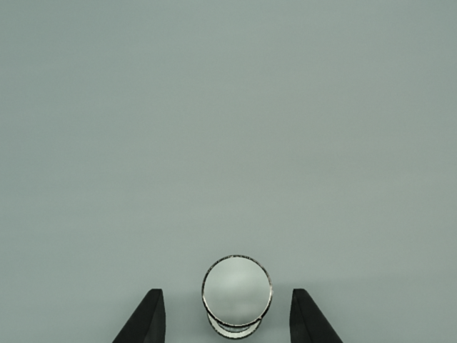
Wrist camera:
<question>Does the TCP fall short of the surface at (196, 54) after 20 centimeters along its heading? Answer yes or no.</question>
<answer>No.</answer>
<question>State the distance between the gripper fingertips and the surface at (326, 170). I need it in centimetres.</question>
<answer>Approximately 7.2 centimeters.</answer>
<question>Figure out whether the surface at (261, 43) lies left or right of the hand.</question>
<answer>Right.</answer>
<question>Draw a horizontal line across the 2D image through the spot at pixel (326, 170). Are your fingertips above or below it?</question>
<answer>Below.</answer>
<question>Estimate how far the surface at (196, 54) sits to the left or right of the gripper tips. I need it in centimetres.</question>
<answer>Left: 1.4 centimeters.</answer>
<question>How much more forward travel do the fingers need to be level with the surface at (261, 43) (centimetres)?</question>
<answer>Approximately 11.0 centimeters.</answer>
